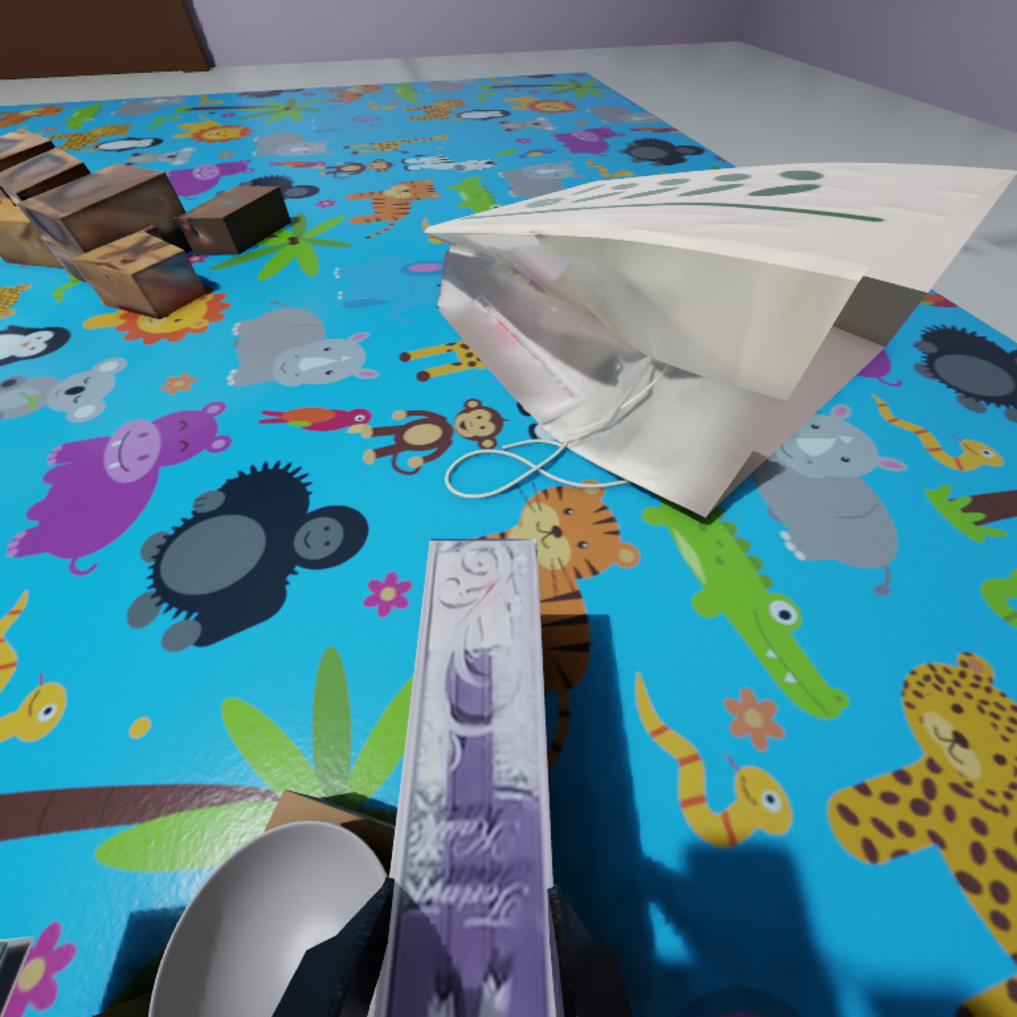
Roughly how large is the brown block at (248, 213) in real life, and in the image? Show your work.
Physical size ~ 14.6 cm
Edge pixels: (190, 244), (282, 196)
Apparent size = sqrt((282 - 190)**2 + (244 - 196)**2) = 104 px
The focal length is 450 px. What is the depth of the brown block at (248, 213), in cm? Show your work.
Distance = focal length * physical size / apparent size = 450 * 14.6 / 104 = 63.2 cm
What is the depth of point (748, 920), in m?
0.21
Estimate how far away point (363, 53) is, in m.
1.38
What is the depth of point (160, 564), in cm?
32.9
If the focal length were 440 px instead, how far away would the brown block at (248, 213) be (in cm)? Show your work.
Distance = focal length * physical size / apparent size = 440 * 14.6 / 104 = 61.8 cm
